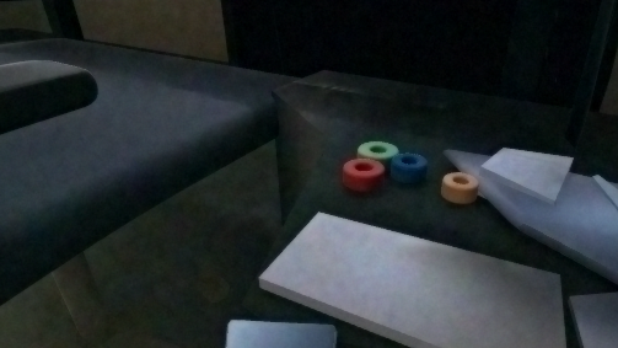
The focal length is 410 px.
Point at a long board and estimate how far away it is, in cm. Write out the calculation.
Location: (465, 309)
Edges: (296, 236), (566, 343)
Apparent size = √((566 − 296)² + (343 − 236)²) = 290 px
Actual size ≈ 16.1 cm
Distance = focal length × actual size / apparent size = 410 × 16.1 / 290 = 22.8 cm
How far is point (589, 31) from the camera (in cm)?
100.2
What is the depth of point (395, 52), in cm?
135.1
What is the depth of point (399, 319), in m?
0.208
